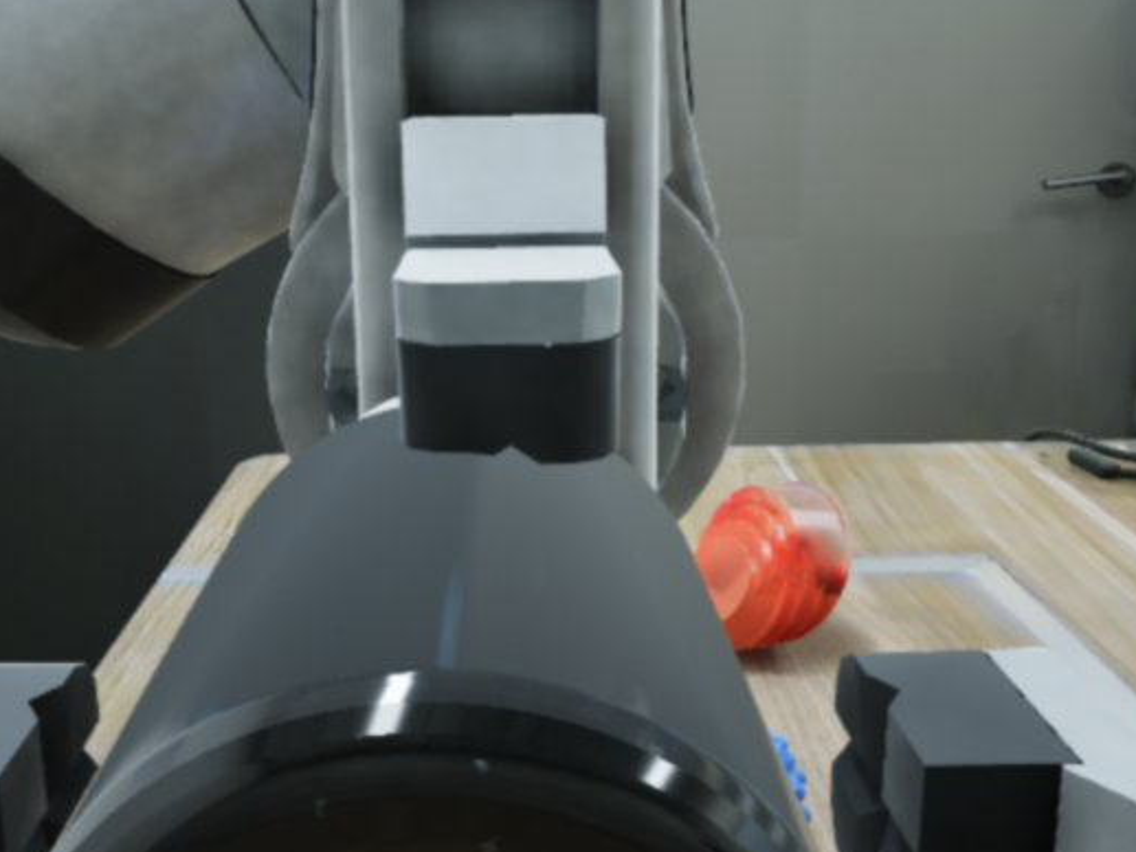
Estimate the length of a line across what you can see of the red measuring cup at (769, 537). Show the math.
True span ≈ 7.4 cm
Endpoints: (747, 485), (810, 632)
Apparent span = √((810 - 747)² + (632 - 485)²) = 160 px
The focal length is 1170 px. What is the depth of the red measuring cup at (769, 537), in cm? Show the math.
Distance from the camera = focal length · true span / apparent span = 1170 · 7.4 / 160 = 54.1 cm
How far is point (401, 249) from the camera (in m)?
0.134
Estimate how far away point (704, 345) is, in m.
0.213
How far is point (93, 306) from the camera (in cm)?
28.0
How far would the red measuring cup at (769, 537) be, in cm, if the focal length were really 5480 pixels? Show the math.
Distance from the camera = focal length · true span / apparent span = 5480 · 7.4 / 160 = 253.4 cm
